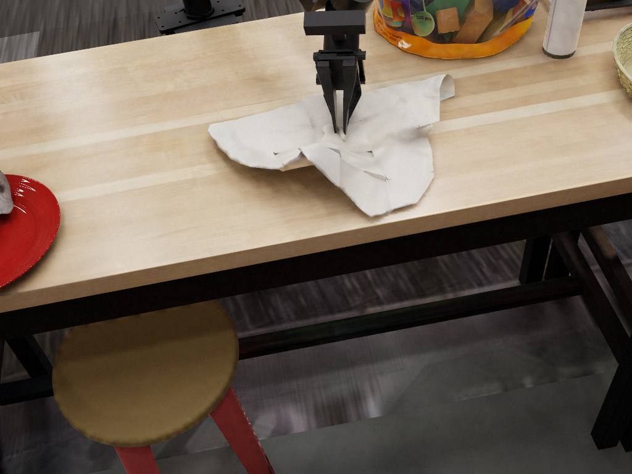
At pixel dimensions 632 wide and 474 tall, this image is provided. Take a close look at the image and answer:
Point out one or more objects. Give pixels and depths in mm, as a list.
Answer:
- white cloth (386, 173): 1161 mm

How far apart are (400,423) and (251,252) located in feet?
3.466

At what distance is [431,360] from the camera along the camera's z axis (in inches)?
83.18

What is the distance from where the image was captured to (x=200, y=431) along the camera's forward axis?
2.036 metres

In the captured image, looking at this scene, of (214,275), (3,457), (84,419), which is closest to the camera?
(214,275)

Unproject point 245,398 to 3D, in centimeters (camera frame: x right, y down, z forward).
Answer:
(-19.3, 44.5, 208.8)

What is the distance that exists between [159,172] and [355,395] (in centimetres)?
106.0

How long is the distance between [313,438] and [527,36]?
1149mm

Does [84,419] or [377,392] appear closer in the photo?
[84,419]

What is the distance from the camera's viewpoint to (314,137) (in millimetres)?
1202

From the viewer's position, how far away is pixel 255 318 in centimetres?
226.4

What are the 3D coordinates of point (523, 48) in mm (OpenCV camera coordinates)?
(374, -340, 1366)

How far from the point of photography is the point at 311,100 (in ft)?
4.191

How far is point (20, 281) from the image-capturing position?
1.090m

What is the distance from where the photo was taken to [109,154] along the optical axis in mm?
1261

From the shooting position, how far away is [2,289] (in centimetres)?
108.4

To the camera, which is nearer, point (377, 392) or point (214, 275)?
point (214, 275)

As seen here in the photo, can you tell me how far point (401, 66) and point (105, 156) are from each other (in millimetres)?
540
